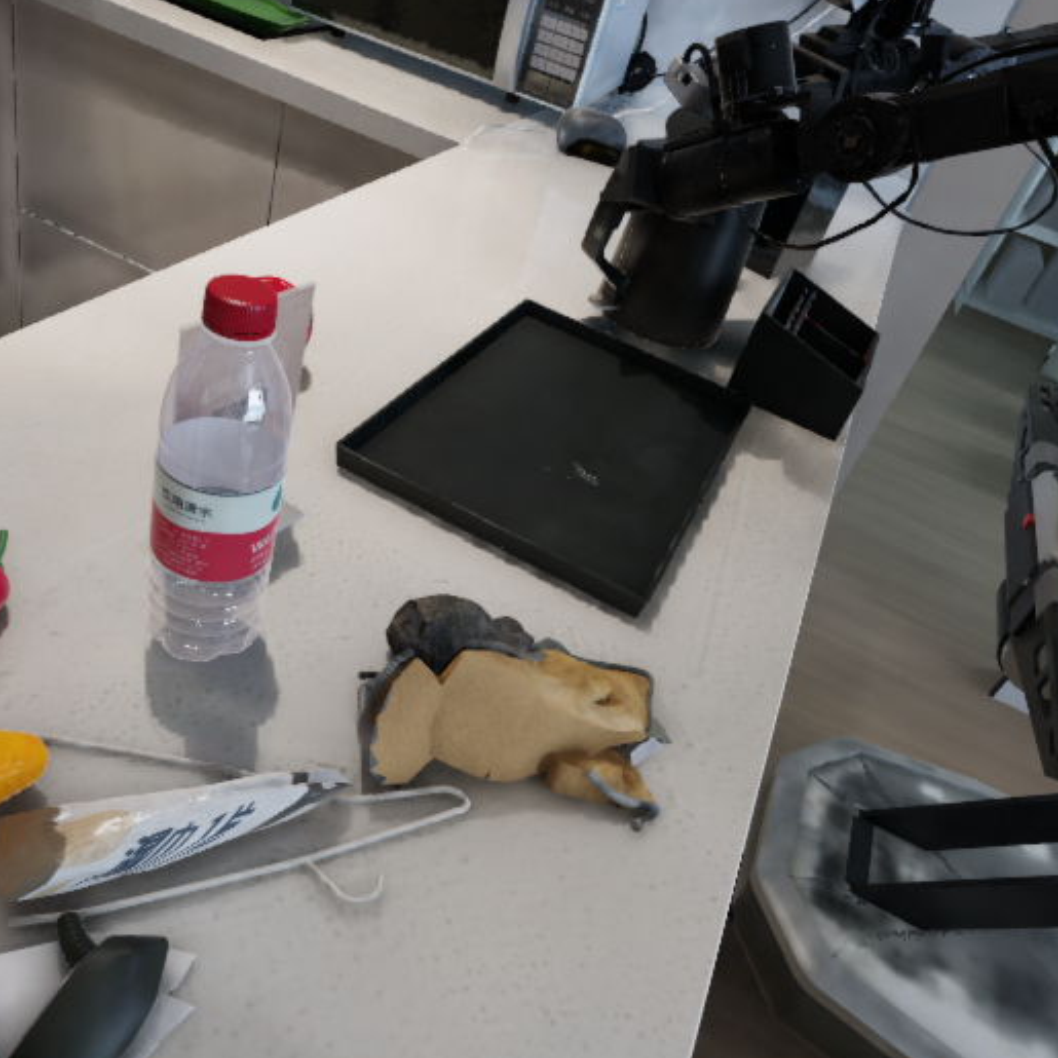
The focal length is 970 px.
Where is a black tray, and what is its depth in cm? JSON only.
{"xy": [541, 469], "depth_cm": 73.8}
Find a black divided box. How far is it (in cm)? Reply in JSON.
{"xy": [791, 360], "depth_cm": 89.2}
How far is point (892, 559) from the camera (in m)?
2.398
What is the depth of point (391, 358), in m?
0.822
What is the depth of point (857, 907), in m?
1.239
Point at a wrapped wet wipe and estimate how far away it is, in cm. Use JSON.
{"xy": [177, 816], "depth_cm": 41.1}
